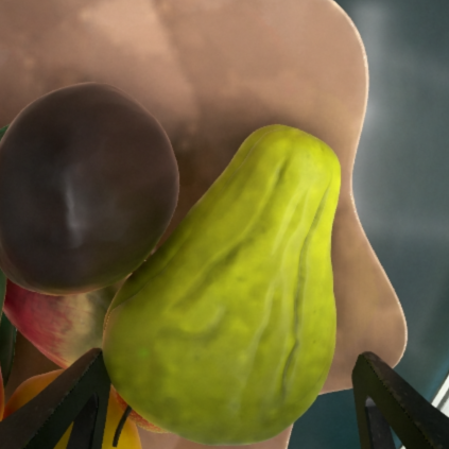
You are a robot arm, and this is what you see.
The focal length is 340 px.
In this image, is the spot at pixel (179, 154) less than 100mm from the tips of the fingers? (Y/N)
Answer:
Y
What forward distance along the gripper's pointing direction separates the fingertips from the spot at pixel (187, 110)?
Answer:
41mm
How far must the end effector travel sideways and vertically to aim directly at the spot at pixel (187, 110)?
Answer:
14mm left, 67mm up
